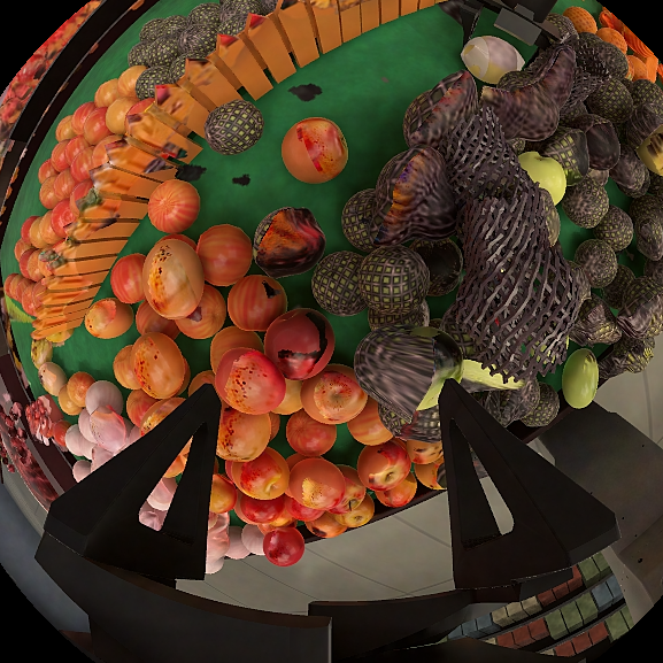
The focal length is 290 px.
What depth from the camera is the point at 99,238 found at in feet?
1.020

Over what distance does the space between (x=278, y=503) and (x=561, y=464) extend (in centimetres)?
54.9

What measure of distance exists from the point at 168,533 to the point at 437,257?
0.305m

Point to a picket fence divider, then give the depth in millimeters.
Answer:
(253, 54), 215 millimeters

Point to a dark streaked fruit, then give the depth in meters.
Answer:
[407,375], 0.177 meters

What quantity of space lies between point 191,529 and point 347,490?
33.9cm

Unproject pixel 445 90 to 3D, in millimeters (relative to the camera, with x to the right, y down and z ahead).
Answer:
(78, -170, 139)

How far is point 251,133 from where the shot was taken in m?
0.268

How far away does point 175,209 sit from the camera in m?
0.291

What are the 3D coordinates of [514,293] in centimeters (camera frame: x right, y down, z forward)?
(9.8, -2.0, 13.2)

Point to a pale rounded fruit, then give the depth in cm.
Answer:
(486, 60), 20.1 cm

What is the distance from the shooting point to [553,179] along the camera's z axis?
206 millimetres

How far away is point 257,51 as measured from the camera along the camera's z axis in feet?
0.686

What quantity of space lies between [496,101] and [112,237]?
0.501 metres

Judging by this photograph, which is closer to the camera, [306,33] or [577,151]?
[577,151]

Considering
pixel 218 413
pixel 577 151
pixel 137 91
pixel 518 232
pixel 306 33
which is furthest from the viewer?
pixel 137 91

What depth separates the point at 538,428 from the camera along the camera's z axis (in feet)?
1.149

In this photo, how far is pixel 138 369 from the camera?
29.0 centimetres

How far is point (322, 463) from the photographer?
34.5cm

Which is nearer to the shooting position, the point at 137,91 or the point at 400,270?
the point at 400,270

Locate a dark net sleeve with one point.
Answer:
(510, 160)
